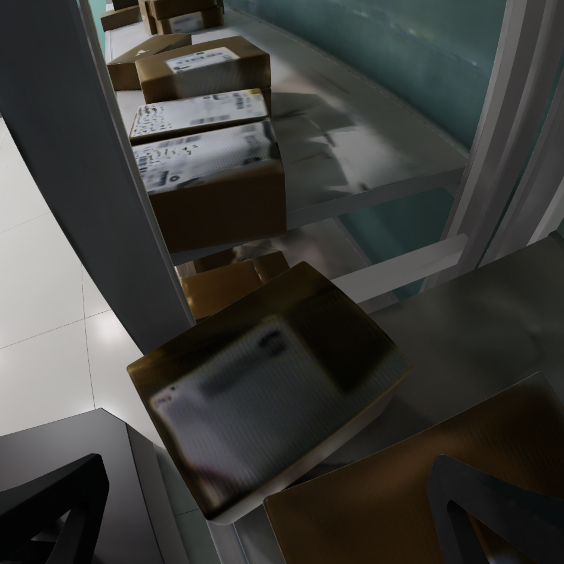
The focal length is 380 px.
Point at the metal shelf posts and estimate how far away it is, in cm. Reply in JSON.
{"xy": [18, 49], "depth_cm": 7.5}
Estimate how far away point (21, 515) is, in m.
0.06
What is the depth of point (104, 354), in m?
1.26
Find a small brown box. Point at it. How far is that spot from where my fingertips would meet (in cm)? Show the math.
Where the fingertips would meet: at (268, 481), depth: about 9.8 cm
Small brown box: at (218, 388), depth: about 16.6 cm
Ahead = object depth - fingertip depth = 16.6 - 9.8 = 6.8 cm
Right of the fingertips: about -2.3 cm
Down from the fingertips: about -1.0 cm
Total distance = sqrt(ahead^2 + right^2 + down^2) = sqrt(6.8^2 + (-2.3)^2 + (-1.0)^2) = 7.2 cm
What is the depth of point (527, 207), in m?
0.34
